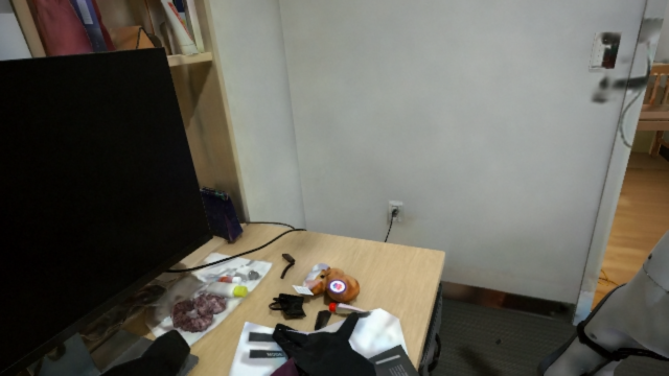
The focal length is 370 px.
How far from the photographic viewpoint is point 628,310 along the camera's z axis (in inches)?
16.32

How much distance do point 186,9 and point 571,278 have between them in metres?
1.717

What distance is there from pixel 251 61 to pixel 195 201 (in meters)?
0.925

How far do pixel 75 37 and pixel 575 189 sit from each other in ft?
5.240

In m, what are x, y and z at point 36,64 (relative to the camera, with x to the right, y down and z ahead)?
(-0.350, -0.145, 0.431)

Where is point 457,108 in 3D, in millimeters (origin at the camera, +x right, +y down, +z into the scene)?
(489, -319, 1465)

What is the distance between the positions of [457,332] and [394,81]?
1.128m

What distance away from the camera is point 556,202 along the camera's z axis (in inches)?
57.50

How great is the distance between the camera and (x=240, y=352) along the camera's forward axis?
0.624 meters

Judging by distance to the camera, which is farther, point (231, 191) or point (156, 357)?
point (231, 191)

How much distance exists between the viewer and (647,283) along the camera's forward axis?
15.38 inches

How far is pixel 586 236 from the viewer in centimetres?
146.8

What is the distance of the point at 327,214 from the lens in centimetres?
192.2

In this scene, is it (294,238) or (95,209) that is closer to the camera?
(95,209)

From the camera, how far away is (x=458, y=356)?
4.980 feet

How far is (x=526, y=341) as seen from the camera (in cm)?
156.4
